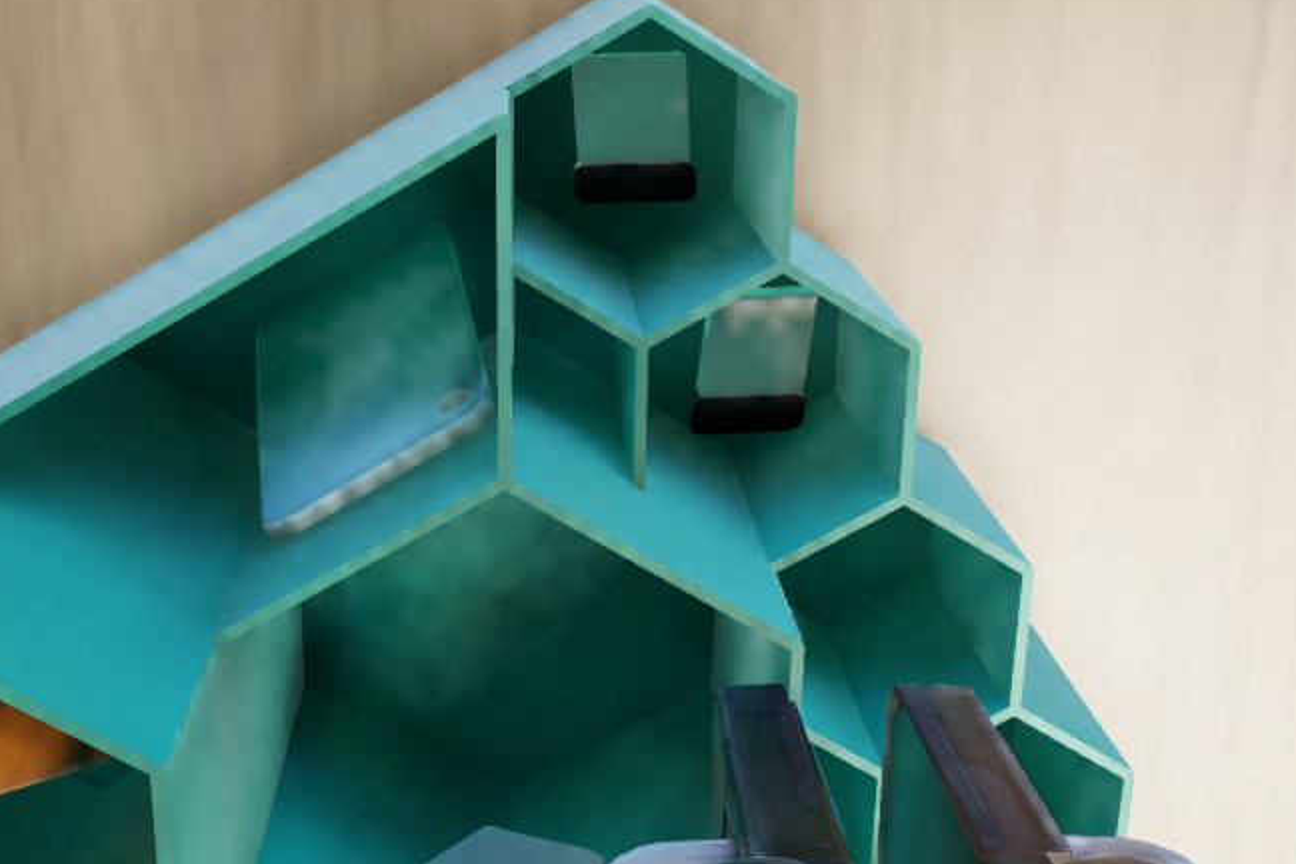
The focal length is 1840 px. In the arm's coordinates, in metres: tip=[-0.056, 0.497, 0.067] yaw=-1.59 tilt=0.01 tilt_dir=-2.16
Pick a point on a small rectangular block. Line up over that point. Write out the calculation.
Small rectangular block: at (647, 137)
Where the gripper would land: (762, 580)
Gap right in the picture ≈ -0.016 m
Gap up in the picture ≈ 0.053 m
Picture right, in the arm's axes = (cos(yaw), sin(yaw)) = (cos(-1.59), sin(-1.59)) = (-0.019, -1.000)
Picture up, in the arm's axes = (-sin(yaw), cos(yaw)) = (1.000, -0.019)
Move = gap right × picture right + gap up × picture up = -0.016 × (-0.019, -1.000) + 0.053 × (1.000, -0.019) = (0.053, 0.015) m
Goal = tip + move = (-0.056, 0.497) + (0.053, 0.015) = (-0.003, 0.512) m
Length of the move = √(0.053² + 0.015²) = 0.055 m
Already lined up (within 0.02 m)? 0.055 ≥ 0.02, so no
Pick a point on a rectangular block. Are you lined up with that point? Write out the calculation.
Rectangular block: at (327, 359)
Where the gripper would land: (762, 580)
Gap right in the picture ≈ -0.050 m
Gap up in the picture ≈ 0.031 m
Picture right, in the arm's axes = (cos(yaw), sin(yaw)) = (cos(-1.59), sin(-1.59)) = (-0.019, -1.000)
Picture up, in the arm's axes = (-sin(yaw), cos(yaw)) = (1.000, -0.019)
Move = gap right × picture right + gap up × picture up = -0.050 × (-0.019, -1.000) + 0.031 × (1.000, -0.019) = (0.032, 0.049) m
Goal = tip + move = (-0.056, 0.497) + (0.032, 0.049) = (-0.024, 0.546) m
Length of the move = √(0.032² + 0.049²) = 0.059 m
Lined up (within 0.02 m)? 0.059 ≥ 0.02, so no
